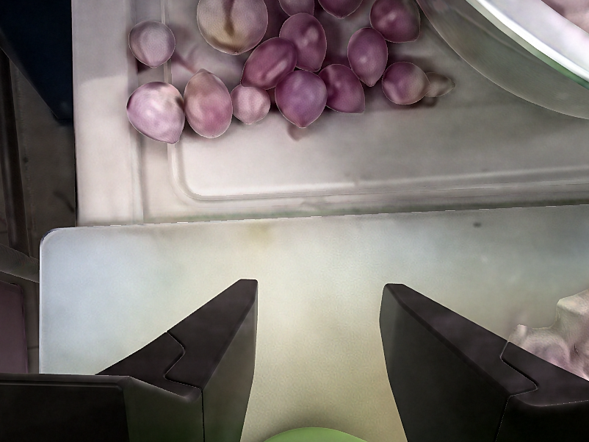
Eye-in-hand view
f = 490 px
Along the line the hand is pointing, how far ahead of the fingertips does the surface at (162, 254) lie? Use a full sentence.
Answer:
In the pointing direction, the distance still to close between the jaws and the surface at (162, 254) is 4 inches.
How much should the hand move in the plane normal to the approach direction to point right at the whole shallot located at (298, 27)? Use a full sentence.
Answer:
Lining the jaws up with the whole shallot located at (298, 27) requires a translation of 0 inches left and 2 inches up.
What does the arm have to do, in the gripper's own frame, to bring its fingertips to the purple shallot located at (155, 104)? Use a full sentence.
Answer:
Move the gripper 3 inches left, 1 inch up and 6 inches forward.
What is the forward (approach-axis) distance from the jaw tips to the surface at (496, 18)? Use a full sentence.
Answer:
Ignoring sideways offset, the surface at (496, 18) is ahead of the fingertips along the approach axis by 2 inches.
